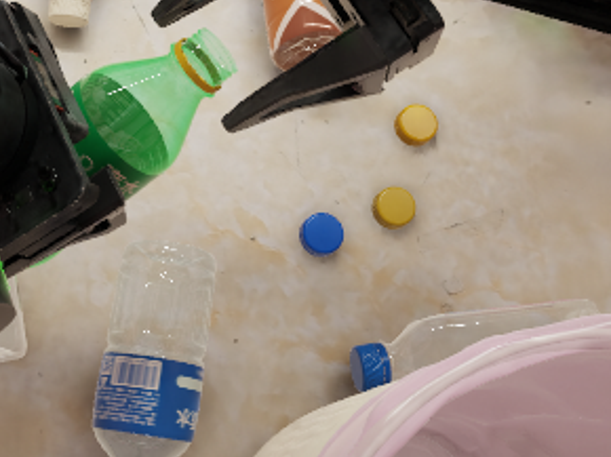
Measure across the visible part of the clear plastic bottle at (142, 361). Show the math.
True size ≈ 6.2 cm
Edges: (103, 354), (204, 373)
Size in the image = √((204 − 103)² + (373 − 354)²) = 103 px
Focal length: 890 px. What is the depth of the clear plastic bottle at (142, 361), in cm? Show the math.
Depth = focal length × true size ÷ size in the image = 890 × 6.2 ÷ 103 = 53.6 cm
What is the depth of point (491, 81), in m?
0.67
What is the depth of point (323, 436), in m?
0.39
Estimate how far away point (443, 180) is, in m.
0.64
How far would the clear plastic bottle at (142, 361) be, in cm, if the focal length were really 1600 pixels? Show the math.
Depth = focal length × true size ÷ size in the image = 1600 × 6.2 ÷ 103 = 96.3 cm
